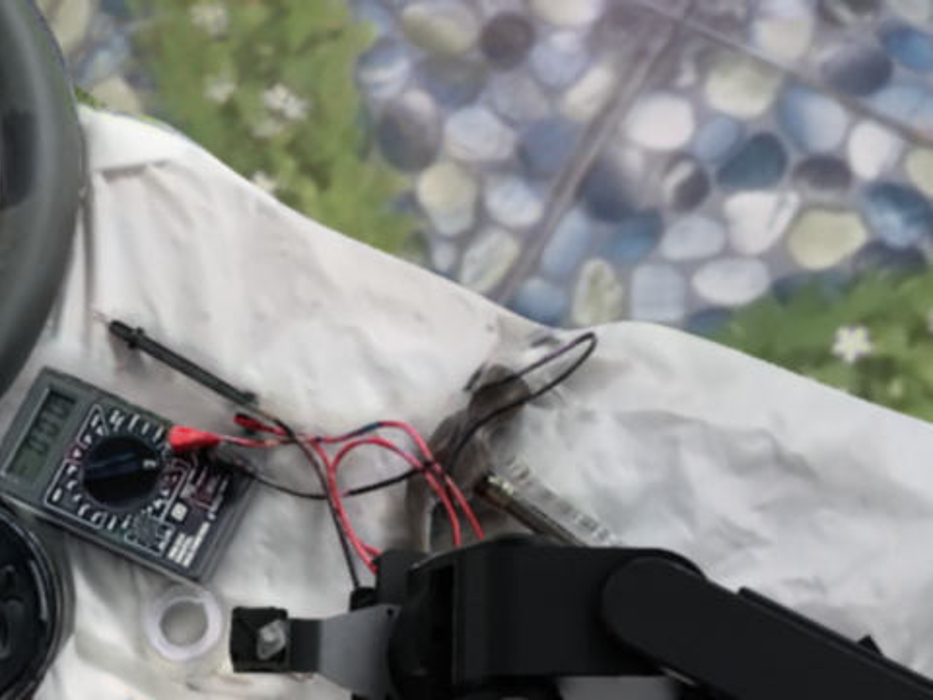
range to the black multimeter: 1.8 m
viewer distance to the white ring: 1.8 m
